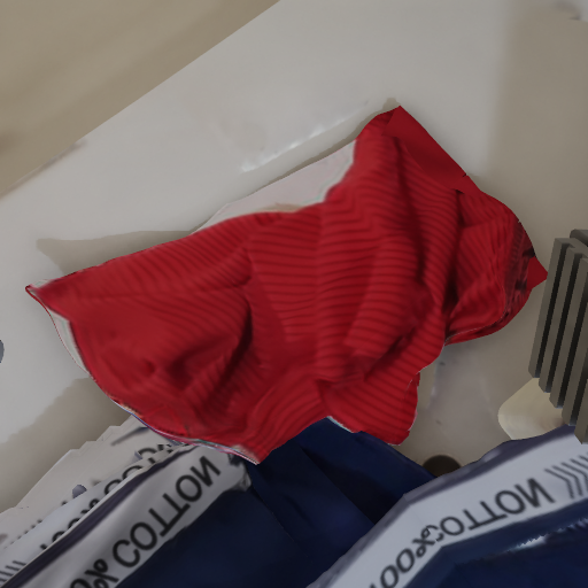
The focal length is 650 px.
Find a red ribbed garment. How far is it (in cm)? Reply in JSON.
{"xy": [384, 246], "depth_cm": 32.9}
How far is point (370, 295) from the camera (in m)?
0.31
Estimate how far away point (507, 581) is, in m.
0.30
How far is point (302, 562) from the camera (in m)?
0.30
